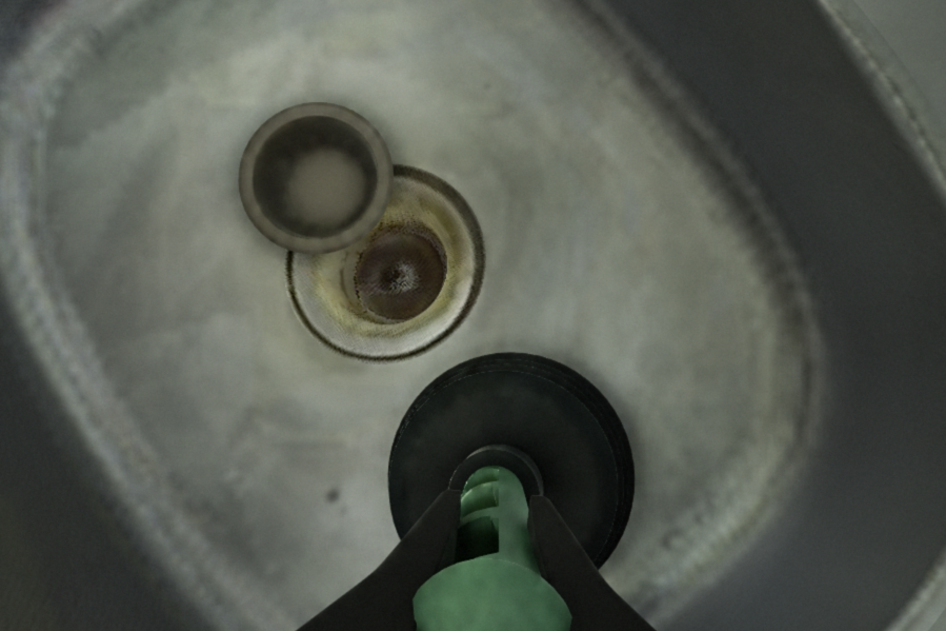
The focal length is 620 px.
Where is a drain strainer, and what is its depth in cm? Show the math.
Position in the image: (346, 163)
Edges: (261, 233), (370, 123)
Size in the image = √((370 - 261)² + (233 - 123)²) = 155 px
Real size ≈ 6.9 cm
Distance = focal length · real size / size in the image = 620 · 6.9 / 155 = 27.6 cm
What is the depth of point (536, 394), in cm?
20.3
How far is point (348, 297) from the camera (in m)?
0.309
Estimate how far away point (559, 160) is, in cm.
28.4
